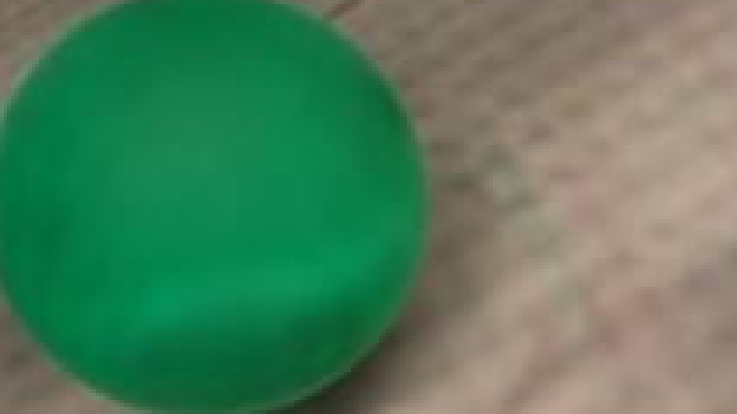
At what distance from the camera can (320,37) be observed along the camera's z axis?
0.157 m

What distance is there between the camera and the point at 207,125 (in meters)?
0.142

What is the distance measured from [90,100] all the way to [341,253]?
36mm

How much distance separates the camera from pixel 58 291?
0.147 metres

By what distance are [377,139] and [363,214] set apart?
0.035 feet

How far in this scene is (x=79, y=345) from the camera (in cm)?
15.0

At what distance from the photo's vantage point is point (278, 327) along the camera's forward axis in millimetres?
147

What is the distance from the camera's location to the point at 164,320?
144 mm

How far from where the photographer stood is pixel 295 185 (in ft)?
0.470

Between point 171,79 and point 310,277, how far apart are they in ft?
0.096

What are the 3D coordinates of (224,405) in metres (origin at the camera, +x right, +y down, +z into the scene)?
(-0.019, 0.026, 0.156)

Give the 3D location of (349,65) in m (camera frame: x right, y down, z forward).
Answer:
(-0.003, -0.019, 0.156)

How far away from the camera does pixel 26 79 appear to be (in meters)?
0.157

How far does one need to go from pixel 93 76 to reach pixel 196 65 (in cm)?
1.3
